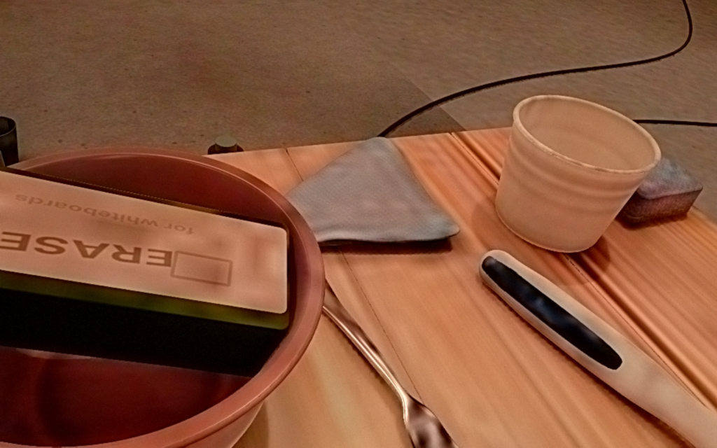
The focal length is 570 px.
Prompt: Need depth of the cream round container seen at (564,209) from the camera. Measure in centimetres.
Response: 36.0 centimeters or so.

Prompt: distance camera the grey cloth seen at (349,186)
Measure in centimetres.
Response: 39.6 centimeters or so.

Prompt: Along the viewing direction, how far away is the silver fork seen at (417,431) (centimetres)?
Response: Maybe 26.0 centimeters.

